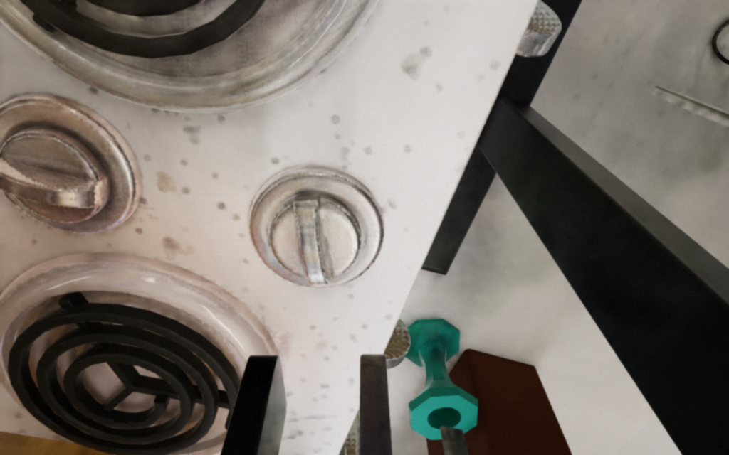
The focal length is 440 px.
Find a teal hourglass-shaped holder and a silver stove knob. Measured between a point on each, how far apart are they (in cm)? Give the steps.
Teal hourglass-shaped holder: at (451, 404), depth ~ 79.9 cm
Silver stove knob: at (316, 237), depth ~ 15.5 cm
Difference across the image ~ 36.7 cm
Depth difference = 79.9 - 15.5 = 64.4 cm
Straight-line distance = sqrt(difference across the image**2 + depth difference**2) = sqrt(36.7**2 + 64.4**2) = 74.1 cm
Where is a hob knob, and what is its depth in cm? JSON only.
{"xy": [39, 176], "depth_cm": 14.6}
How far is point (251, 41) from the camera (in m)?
0.133
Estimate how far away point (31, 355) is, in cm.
20.3
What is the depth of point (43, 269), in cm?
17.9
